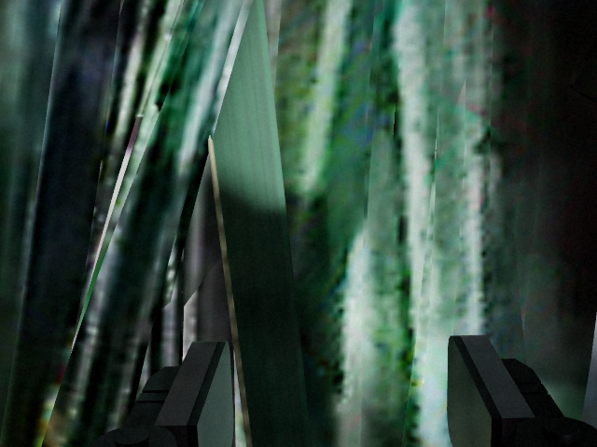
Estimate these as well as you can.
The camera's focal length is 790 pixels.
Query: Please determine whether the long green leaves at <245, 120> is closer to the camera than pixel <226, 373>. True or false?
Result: false
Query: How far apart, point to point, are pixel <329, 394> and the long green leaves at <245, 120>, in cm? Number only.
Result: 10
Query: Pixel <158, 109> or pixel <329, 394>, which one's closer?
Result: pixel <158, 109>
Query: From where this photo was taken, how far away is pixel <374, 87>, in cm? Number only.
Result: 24
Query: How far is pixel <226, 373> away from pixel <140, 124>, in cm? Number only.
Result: 10
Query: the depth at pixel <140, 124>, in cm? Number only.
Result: 23
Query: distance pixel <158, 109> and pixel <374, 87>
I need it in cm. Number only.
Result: 7
